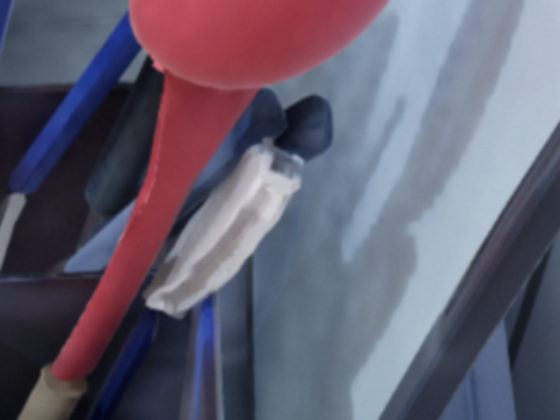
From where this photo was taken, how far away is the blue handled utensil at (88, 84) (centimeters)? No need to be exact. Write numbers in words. Fifty-three centimetres
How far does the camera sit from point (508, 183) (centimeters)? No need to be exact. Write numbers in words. Forty-seven centimetres
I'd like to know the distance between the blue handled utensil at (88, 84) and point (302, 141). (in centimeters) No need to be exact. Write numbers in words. Six centimetres
